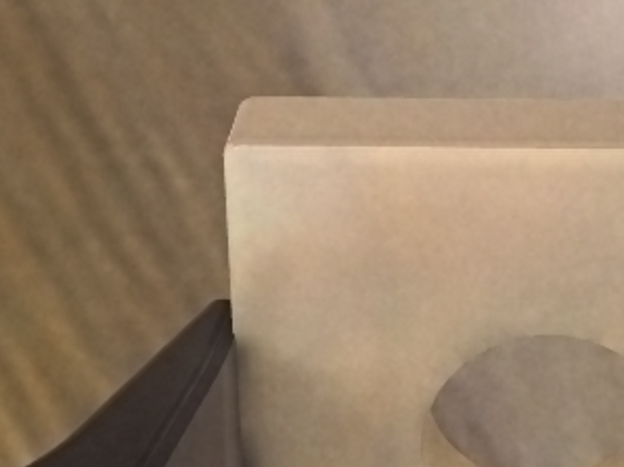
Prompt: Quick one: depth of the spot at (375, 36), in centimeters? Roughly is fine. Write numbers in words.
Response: Seventeen centimetres

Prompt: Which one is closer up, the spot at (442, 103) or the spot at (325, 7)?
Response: The spot at (442, 103)

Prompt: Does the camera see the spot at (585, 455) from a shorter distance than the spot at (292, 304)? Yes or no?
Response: No

